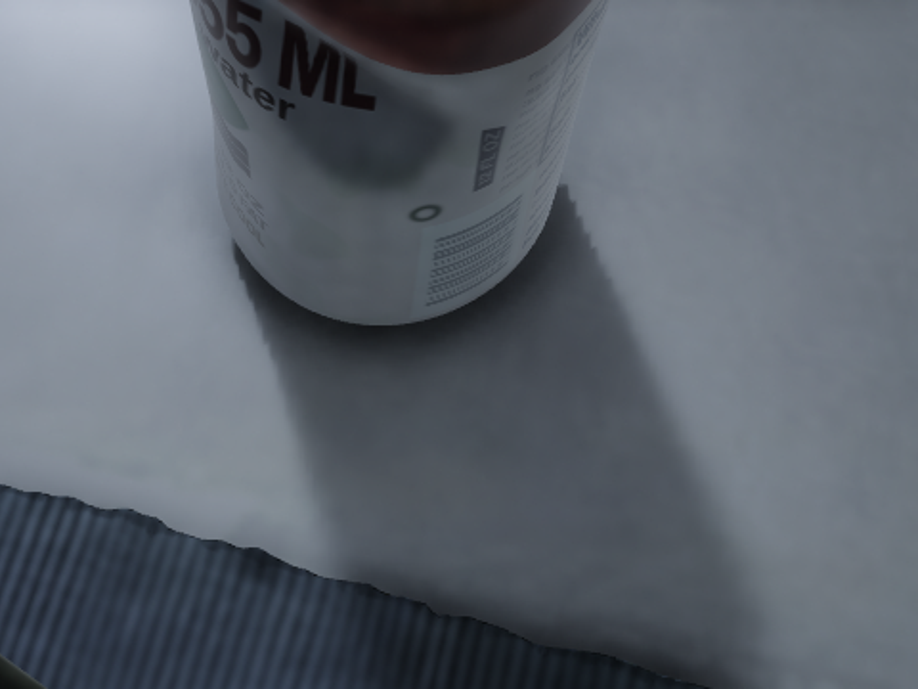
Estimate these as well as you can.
Align with point (322, 242): left or right? Tell me briefly.

Relative to the end effector, point (322, 242) falls on the left.

how much left or right till im lined up with point (343, 364)
Round it. Tell me briefly.

In the left-right direction, point (343, 364) is displaced from the claw by 1 centimeter left.

How far ahead of your fingertips is point (322, 242), counting only the way the gripper faces? Round it. Tell me briefly.

Point (322, 242) lies ahead of the gripper tips, along the gripper axis, by 12 centimeters.

Are the gripper fingertips closer than 11 centimeters to point (811, 540)?

no

How far does the hand need to go straight ahead to be even with point (343, 364)? Round it. Tell me briefly.

Measured along the approach axis, the fingertips are short of point (343, 364) by 14 centimeters.

